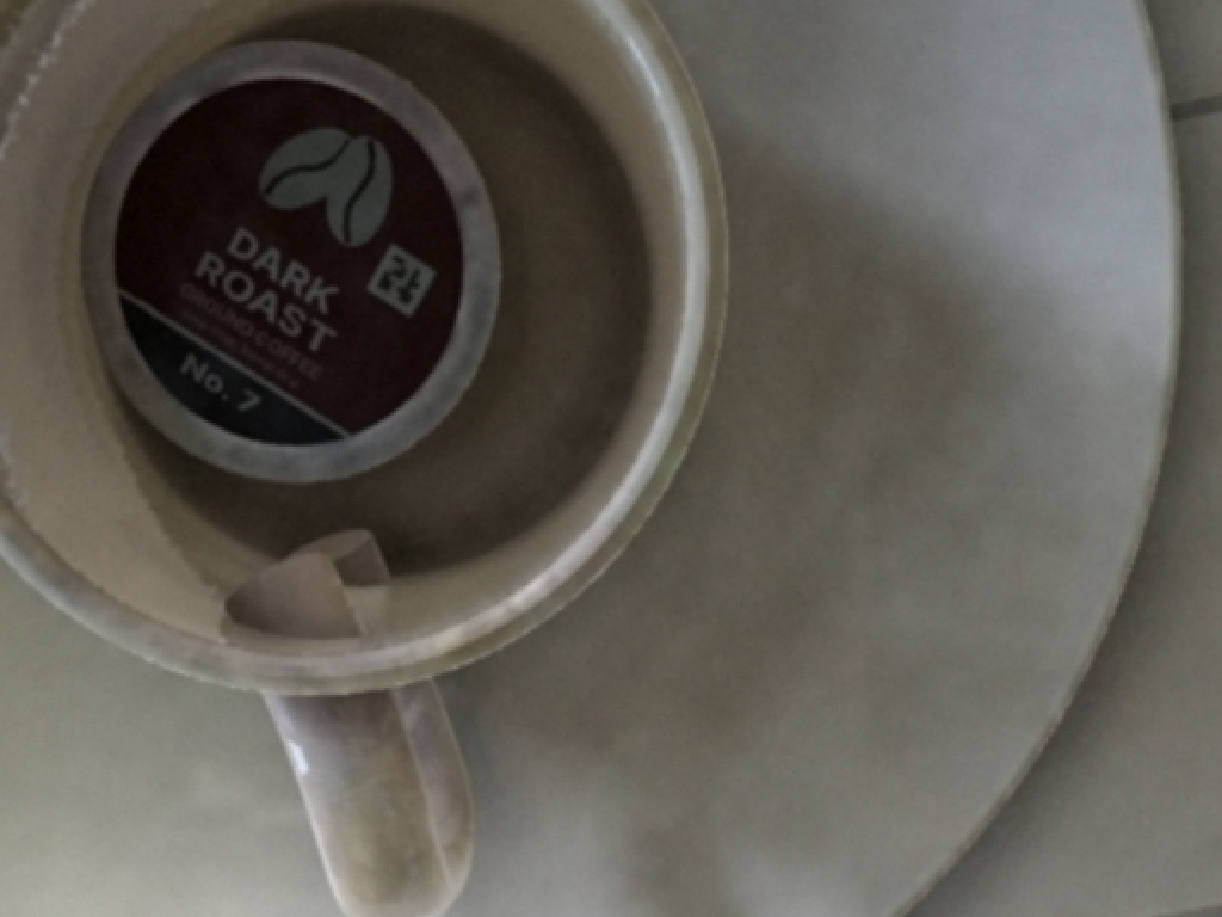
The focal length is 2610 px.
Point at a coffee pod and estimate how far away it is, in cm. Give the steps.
Pixel: (261, 235)
Edges: (291, 41), (291, 481)
Apparent size = 481 - 41 = 440 px
Actual size ≈ 4.9 cm
Depth = focal length × actual size / apparent size = 2610 × 4.9 / 440 = 29.1 cm
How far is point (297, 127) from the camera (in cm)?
29.6
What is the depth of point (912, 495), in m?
0.35
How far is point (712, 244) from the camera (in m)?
0.25
